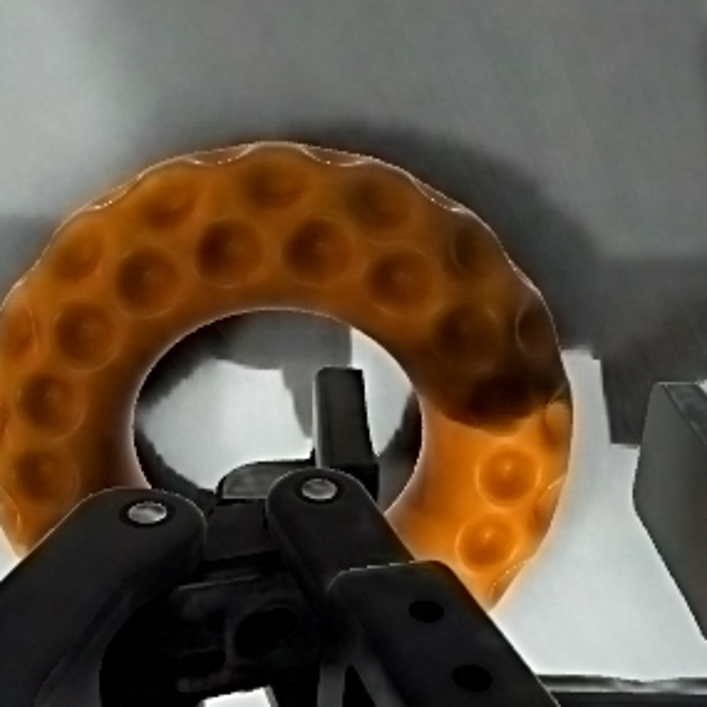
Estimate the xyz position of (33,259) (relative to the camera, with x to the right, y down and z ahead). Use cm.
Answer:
(-4.8, -1.4, 16.9)

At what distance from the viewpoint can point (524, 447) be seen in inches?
6.23

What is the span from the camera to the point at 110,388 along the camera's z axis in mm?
154

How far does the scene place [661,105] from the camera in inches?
6.50

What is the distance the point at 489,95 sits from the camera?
16.3 cm

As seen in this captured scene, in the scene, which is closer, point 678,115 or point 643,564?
point 678,115

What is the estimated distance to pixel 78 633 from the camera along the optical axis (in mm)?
96

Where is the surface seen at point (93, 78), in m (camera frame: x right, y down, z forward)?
(-0.037, -0.039, 0.159)

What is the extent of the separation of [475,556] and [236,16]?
8.5cm

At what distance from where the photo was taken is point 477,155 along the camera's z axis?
0.166 metres

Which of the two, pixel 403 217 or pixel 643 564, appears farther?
pixel 643 564

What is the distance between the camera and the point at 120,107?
16.1 cm

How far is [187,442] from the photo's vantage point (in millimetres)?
181

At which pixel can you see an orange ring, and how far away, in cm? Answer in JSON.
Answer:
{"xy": [455, 306], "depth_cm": 15.0}

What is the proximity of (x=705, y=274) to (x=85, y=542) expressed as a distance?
4.28 inches

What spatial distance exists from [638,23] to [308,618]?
3.79 inches

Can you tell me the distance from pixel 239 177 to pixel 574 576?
0.095 m
